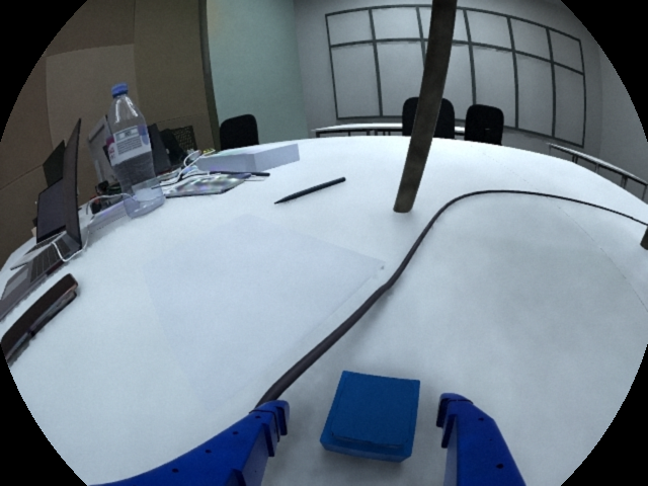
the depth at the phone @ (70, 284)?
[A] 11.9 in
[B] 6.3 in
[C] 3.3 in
[B] 6.3 in
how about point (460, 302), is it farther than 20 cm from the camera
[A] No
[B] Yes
[A] No
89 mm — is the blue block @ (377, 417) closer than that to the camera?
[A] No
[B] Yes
[B] Yes
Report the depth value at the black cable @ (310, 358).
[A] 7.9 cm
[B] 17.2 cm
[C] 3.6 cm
[A] 7.9 cm
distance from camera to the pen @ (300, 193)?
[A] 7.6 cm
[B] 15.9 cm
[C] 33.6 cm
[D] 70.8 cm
[C] 33.6 cm
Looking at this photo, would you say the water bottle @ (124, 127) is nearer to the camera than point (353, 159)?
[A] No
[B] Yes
[B] Yes
